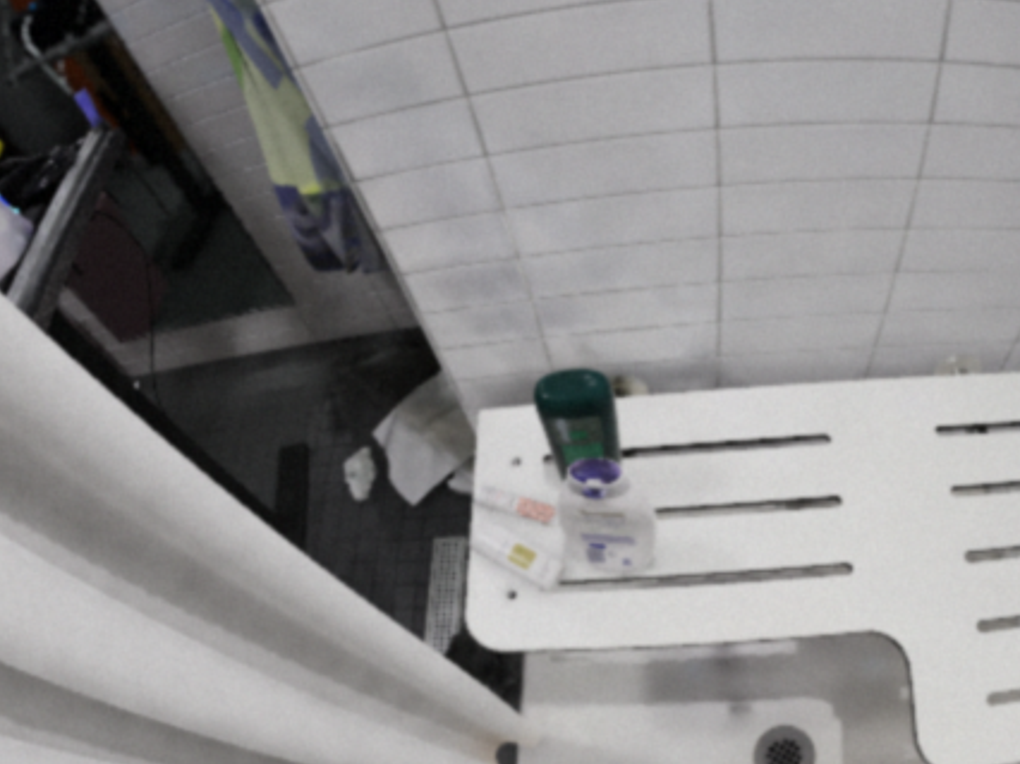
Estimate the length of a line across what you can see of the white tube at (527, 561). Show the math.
Physical size ≈ 12.4 cm
Edge pixels: (474, 531), (559, 579)
Size in the image = sqrt((559 - 474)^2 + (579 - 531)^2) = 98 px
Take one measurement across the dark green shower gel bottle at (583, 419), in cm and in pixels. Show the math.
Physical size ≈ 8.3 cm
Edge pixels: (543, 430), (617, 411)
Size in the image = sqrt((617 - 543)^2 + (430 - 411)^2) = 76 px
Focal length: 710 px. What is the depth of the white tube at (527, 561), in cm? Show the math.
Distance = focal length * physical size / size in the image = 710 * 12.4 / 98 = 89.8 cm
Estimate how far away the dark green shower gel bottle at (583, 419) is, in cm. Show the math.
Distance = focal length * physical size / size in the image = 710 * 8.3 / 76 = 77.5 cm
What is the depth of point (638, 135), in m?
0.624
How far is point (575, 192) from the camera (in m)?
0.695
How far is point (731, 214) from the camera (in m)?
0.699
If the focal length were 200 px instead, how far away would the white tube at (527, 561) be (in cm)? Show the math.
Distance = focal length * physical size / size in the image = 200 * 12.4 / 98 = 25.3 cm
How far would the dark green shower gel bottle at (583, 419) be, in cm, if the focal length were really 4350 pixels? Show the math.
Distance = focal length * physical size / size in the image = 4350 * 8.3 / 76 = 475.1 cm
